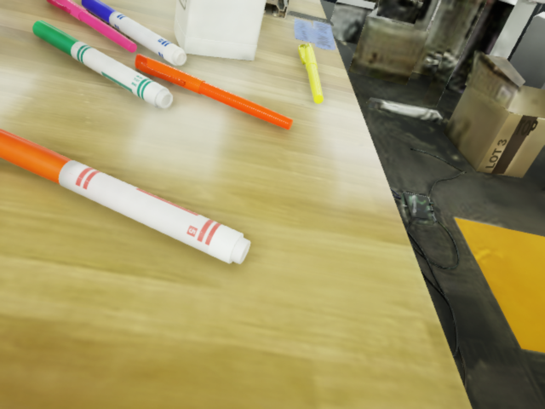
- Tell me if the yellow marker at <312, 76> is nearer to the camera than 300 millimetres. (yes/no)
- no
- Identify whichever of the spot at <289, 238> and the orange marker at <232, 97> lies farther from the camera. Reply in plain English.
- That's the orange marker at <232, 97>.
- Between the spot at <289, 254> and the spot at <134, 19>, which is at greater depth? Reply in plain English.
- the spot at <134, 19>
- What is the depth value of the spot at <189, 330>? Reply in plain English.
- Around 174 millimetres.
